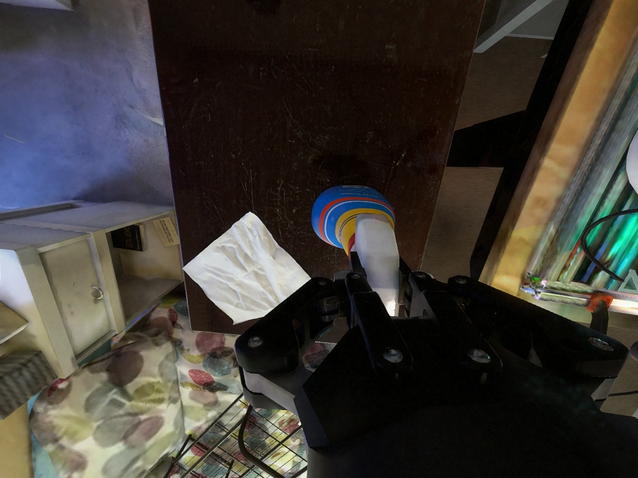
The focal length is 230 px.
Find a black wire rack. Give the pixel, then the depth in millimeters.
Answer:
(258,462), 658 millimeters

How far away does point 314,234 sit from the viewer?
1.424 ft

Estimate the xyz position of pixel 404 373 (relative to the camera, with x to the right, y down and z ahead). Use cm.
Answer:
(2.4, 3.8, 6.4)

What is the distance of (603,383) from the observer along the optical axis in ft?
0.24

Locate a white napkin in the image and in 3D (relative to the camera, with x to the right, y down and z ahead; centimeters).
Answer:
(247, 285), at (-15.0, 9.8, 47.6)

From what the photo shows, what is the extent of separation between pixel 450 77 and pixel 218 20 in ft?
1.17

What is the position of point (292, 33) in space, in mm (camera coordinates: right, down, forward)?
(-39, -306, 335)

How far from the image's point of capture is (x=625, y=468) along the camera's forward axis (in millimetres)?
28

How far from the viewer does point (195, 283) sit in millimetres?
482

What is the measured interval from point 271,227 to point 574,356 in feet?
1.33

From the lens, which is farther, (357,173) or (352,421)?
(357,173)

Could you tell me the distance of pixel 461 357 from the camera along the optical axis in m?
0.07

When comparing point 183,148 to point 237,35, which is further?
point 183,148

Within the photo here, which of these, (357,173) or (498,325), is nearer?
(498,325)

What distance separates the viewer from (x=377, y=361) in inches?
2.65

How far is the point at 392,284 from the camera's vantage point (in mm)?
137

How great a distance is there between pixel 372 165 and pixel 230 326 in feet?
1.50

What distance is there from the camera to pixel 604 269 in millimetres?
327

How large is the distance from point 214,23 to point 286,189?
262 mm

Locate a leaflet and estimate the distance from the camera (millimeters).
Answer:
[168,238], 1216 millimeters
